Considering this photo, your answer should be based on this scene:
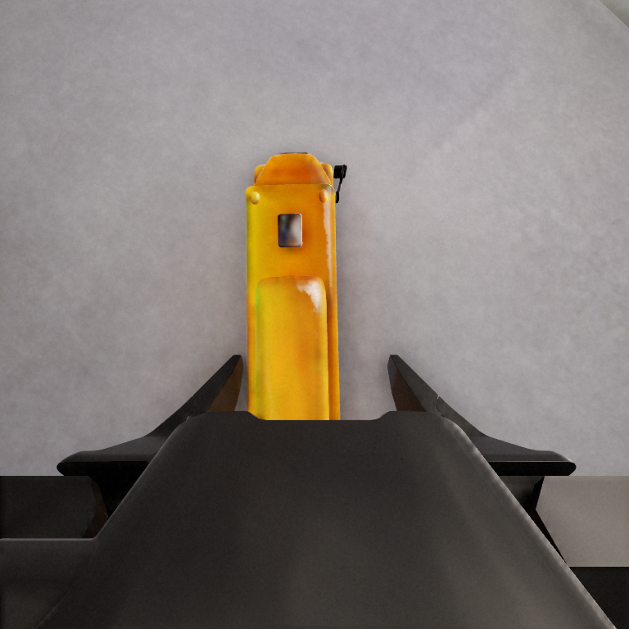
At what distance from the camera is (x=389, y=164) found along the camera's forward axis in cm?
18.3

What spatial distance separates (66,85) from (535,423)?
395 mm

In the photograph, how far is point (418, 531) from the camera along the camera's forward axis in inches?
0.89

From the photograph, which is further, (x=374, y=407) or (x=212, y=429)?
(x=374, y=407)

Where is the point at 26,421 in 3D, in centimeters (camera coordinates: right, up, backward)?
(-18.8, -7.0, -17.3)

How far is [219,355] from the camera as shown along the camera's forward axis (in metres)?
0.175

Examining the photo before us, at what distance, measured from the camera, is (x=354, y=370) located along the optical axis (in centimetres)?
17.5

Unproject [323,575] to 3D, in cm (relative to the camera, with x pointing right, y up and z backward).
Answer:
(0.1, -1.9, -2.0)

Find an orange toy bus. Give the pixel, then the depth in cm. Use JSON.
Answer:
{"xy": [289, 264], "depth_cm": 12.1}

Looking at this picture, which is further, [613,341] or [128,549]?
[613,341]

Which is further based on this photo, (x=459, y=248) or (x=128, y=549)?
(x=459, y=248)

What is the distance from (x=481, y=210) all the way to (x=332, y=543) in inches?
8.49

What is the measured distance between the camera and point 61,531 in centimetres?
6.2

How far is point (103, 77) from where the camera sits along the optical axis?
7.35 inches

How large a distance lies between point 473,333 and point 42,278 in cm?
29.2

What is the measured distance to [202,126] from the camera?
0.605ft

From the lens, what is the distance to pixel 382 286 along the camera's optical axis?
17.8 cm

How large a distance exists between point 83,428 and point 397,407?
19.9 centimetres
